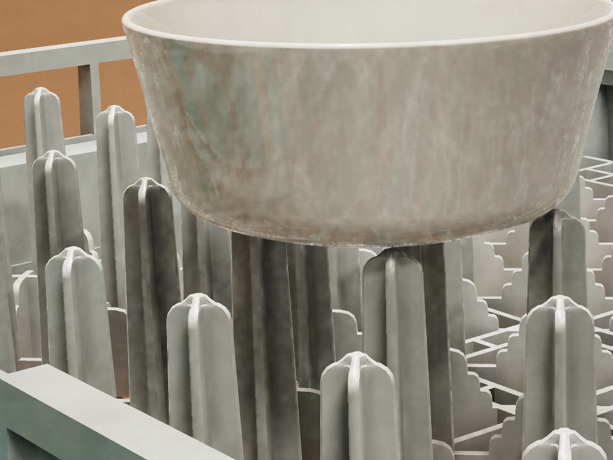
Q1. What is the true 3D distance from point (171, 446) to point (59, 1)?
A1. approx 59.9 cm

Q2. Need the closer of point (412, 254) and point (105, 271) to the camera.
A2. Point (412, 254) is in front.

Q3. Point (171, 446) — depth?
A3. Point (171, 446) sits about 25.1 cm away.

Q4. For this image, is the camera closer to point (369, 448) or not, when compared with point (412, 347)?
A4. Yep.

